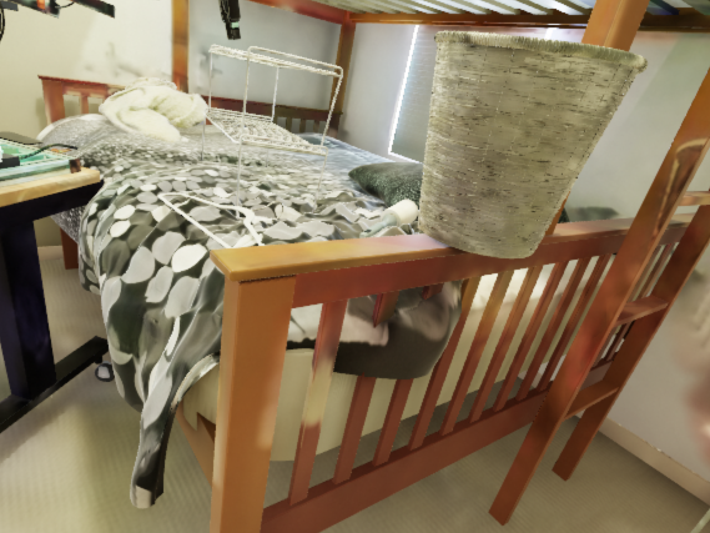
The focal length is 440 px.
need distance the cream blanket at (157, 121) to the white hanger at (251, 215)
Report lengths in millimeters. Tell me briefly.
Roughly 1109 millimeters.
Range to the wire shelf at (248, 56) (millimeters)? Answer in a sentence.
I'd estimate 1007 millimeters.
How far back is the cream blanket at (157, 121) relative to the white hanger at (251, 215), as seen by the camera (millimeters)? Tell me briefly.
Approximately 819 millimeters.
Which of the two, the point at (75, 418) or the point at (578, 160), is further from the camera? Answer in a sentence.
The more distant is the point at (75, 418).
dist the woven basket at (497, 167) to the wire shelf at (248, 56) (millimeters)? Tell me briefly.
676 millimeters
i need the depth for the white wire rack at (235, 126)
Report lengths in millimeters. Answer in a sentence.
The camera is 1313 millimeters from the white wire rack at (235, 126).
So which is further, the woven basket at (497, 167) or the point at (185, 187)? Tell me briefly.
The point at (185, 187), by depth.
